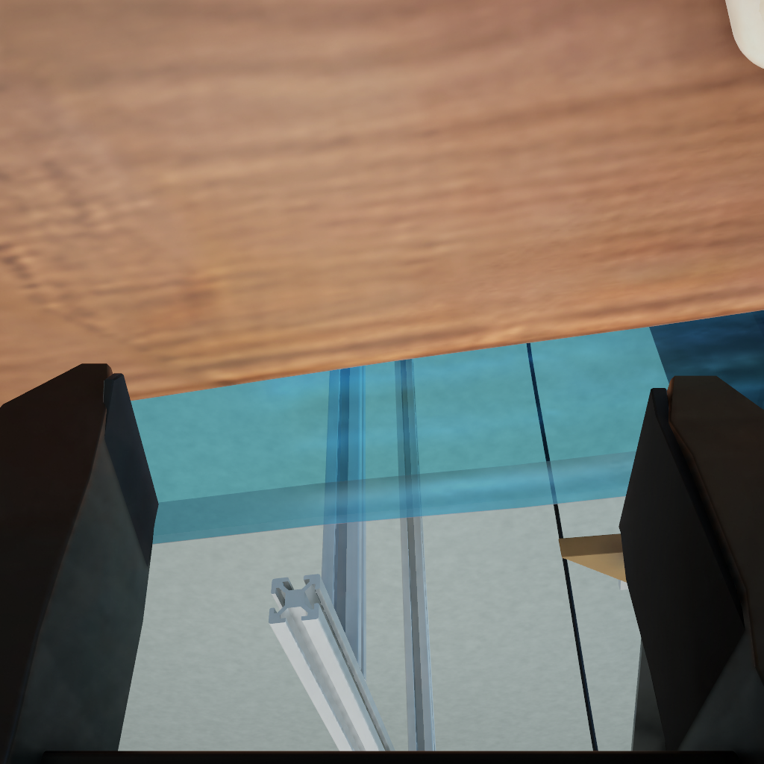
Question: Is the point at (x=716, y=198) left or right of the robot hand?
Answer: Right!

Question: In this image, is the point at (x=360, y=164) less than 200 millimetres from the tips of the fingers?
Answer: Yes

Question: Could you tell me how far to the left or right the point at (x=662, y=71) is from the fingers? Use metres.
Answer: 0.049 metres right, roughly.

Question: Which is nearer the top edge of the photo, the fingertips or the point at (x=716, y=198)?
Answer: The point at (x=716, y=198) is nearer the top of the photo than the fingertips.

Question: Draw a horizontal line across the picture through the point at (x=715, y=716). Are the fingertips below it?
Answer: No.

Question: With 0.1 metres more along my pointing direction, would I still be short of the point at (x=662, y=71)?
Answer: No

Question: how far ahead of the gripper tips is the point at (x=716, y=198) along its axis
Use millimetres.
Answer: 83 millimetres or so.

